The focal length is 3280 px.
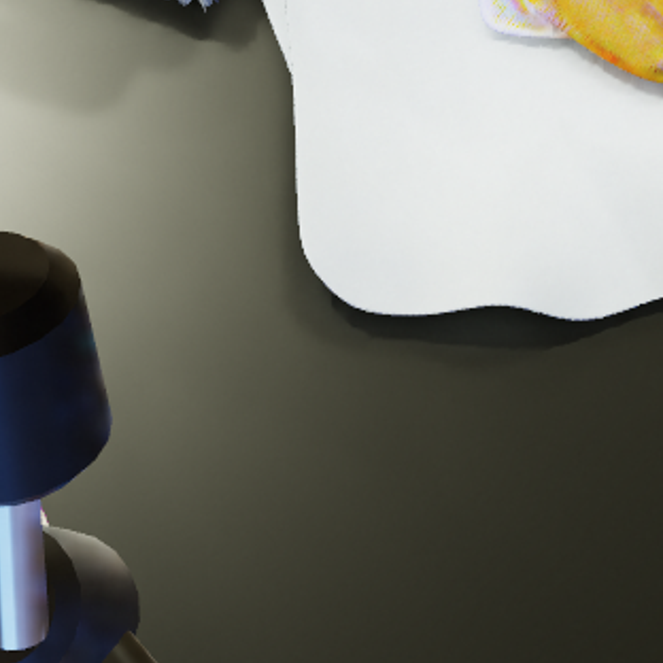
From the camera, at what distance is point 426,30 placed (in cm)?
111.4

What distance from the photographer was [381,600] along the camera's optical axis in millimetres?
1051

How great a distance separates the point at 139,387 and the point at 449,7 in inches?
6.67

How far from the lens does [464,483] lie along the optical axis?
41.82 inches

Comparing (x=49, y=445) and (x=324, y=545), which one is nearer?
(x=49, y=445)

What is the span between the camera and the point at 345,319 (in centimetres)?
108.4

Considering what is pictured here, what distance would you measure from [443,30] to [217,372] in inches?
5.61

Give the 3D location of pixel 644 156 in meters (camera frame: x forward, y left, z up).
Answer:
(1.093, -0.105, 0.059)

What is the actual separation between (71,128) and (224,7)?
6.8 centimetres

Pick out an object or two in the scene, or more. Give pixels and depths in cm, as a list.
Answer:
- white paper (398, 222): 108.5 cm

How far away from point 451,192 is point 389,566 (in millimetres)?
129

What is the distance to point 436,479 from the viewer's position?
106.3cm

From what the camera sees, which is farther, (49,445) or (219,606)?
(219,606)

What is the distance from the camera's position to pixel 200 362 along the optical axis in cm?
108.2

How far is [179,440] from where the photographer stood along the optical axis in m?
1.073

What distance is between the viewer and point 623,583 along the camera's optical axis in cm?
104.8

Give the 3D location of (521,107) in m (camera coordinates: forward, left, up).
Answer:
(1.103, -0.064, 0.076)
